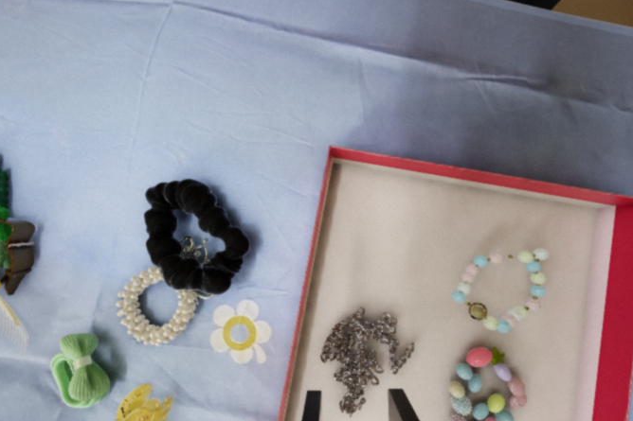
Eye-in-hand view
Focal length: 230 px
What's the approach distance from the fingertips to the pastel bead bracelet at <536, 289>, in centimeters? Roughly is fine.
5
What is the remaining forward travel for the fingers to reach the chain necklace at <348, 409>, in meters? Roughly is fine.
0.05
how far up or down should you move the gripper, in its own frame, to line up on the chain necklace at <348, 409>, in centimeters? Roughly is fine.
down 3
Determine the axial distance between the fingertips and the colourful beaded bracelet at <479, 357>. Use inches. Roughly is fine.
2
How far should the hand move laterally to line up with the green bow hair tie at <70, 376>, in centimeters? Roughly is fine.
left 20
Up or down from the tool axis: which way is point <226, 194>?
up
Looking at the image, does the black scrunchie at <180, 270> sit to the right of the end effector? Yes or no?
No
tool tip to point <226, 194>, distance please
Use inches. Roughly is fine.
6
